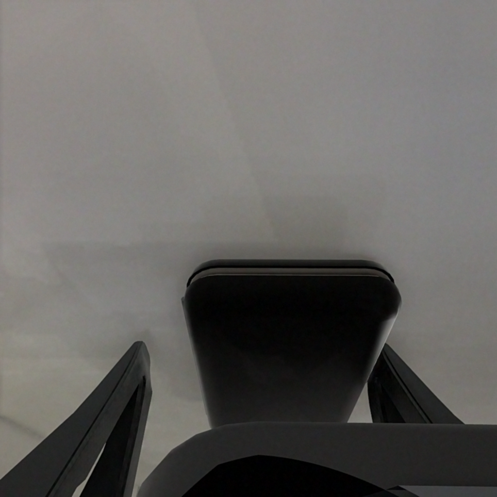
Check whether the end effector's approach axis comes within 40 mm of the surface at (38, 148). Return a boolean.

False

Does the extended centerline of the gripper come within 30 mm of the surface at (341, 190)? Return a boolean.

False

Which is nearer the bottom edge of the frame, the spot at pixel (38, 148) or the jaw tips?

The jaw tips.

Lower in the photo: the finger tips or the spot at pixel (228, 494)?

The spot at pixel (228, 494).

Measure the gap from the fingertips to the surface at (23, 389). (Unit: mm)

131 mm.

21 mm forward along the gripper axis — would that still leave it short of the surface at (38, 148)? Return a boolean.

False

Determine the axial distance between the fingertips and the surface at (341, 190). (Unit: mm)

9 mm.

